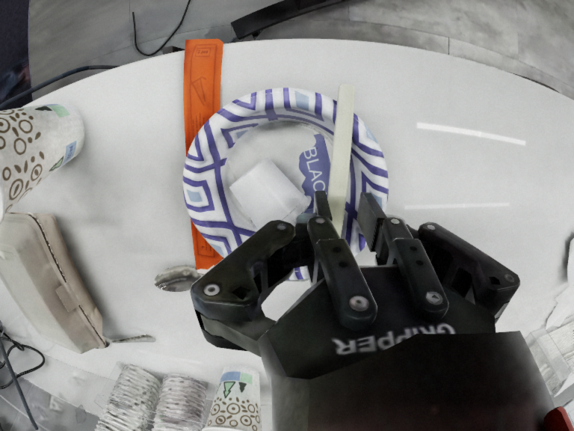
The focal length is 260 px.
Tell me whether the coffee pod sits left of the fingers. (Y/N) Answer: Y.
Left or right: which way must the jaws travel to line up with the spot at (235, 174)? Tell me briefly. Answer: Left, judging by the image.
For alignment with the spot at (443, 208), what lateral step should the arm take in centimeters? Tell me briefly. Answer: 11.9 cm right to line up with the spot at (443, 208).
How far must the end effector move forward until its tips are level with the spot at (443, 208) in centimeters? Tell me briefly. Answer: Roughly 5.5 cm ahead of the tips.
